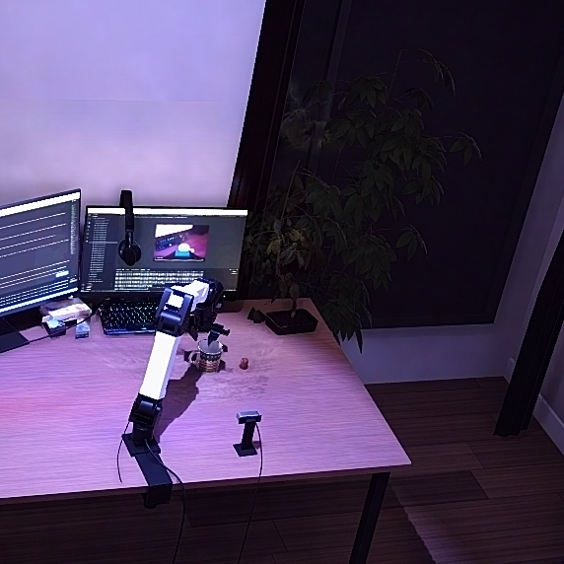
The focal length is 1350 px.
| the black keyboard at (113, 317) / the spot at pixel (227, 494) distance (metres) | 0.9 |
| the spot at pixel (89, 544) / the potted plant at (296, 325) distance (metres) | 1.0 |
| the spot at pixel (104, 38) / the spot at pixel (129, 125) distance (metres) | 0.3 |
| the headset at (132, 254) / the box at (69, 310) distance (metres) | 0.3 |
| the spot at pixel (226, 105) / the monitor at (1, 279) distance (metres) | 0.9 |
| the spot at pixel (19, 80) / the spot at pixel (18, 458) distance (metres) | 1.1 |
